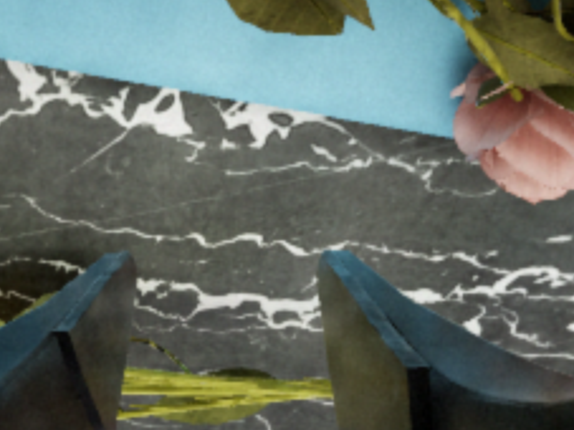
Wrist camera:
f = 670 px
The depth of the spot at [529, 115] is 0.205 meters.
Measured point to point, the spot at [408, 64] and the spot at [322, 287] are 0.112 meters apart.
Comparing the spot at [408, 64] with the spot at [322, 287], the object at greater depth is the spot at [408, 64].
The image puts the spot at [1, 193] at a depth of 0.258 meters.
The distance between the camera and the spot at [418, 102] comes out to 0.239 meters.
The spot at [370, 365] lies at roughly 0.103 meters from the camera.
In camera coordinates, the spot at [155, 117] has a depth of 0.242 meters.
